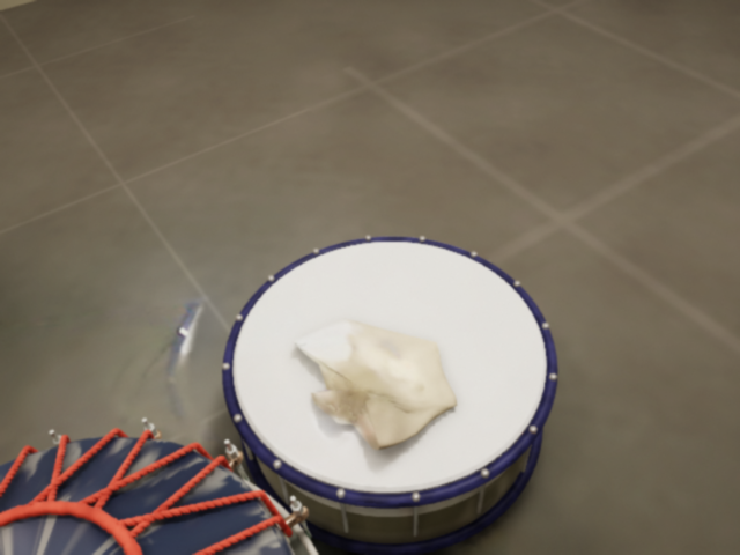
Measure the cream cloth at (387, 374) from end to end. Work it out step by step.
Actual span ≈ 16.0 cm
Endpoints: (314, 401), (440, 356)
Apparent span = √((440 - 314)² + (401 - 356)²) = 134 px
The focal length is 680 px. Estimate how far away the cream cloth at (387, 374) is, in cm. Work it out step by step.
Distance from the camera = focal length × actual span / apparent span = 680 × 16.0 / 134 = 81.2 cm
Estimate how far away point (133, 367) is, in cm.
102.2
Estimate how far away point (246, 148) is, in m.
1.407
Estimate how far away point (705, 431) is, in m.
0.906
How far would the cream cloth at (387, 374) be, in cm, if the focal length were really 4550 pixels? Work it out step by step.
Distance from the camera = focal length × actual span / apparent span = 4550 × 16.0 / 134 = 543.3 cm
